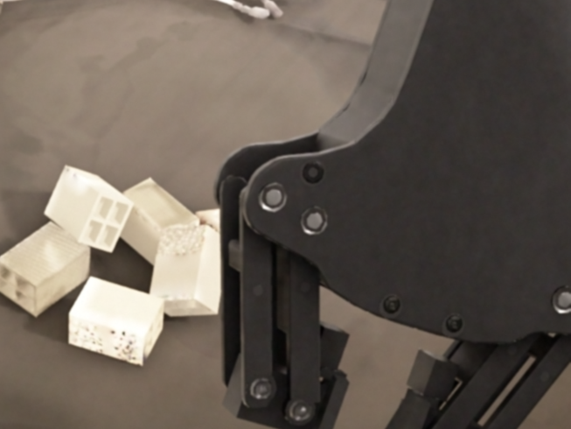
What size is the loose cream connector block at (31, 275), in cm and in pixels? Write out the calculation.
Real size ≈ 2.8 cm
Edges: (6, 295), (78, 241)
Apparent size = √((78 - 6)² + (295 - 241)²) = 90 px
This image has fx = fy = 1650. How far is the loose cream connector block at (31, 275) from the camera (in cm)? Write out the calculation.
Depth = focal length · real size / apparent size = 1650 · 2.8 / 90 = 51.3 cm
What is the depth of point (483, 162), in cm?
34.2
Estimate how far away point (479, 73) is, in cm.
33.7
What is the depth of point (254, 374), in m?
0.347
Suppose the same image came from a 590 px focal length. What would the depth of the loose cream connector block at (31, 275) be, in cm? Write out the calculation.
Depth = focal length · real size / apparent size = 590 · 2.8 / 90 = 18.4 cm
